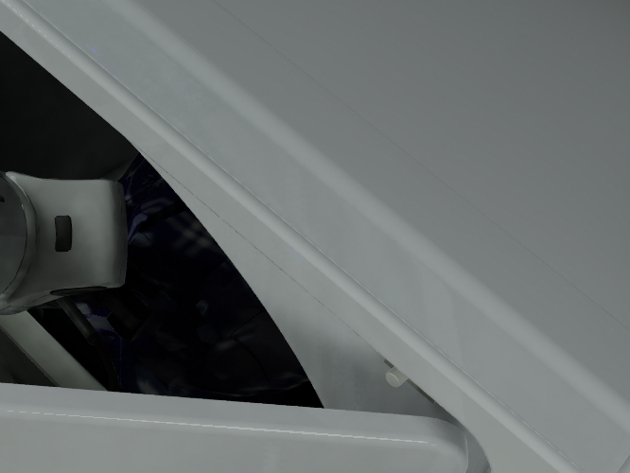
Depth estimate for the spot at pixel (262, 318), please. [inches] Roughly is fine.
The spot at pixel (262, 318) sits about 40 inches away.
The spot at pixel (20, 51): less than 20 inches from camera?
No
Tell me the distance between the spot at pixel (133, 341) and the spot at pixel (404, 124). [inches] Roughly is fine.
19 inches or so.
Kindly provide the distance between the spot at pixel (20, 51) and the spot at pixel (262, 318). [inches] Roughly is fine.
It's about 15 inches.
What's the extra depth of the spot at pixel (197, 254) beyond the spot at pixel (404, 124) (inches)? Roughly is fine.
Roughly 19 inches farther from the camera.
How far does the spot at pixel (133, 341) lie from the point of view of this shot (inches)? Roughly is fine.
About 40 inches.
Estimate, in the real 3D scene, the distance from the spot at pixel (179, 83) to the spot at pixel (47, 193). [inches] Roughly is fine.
approx 10 inches
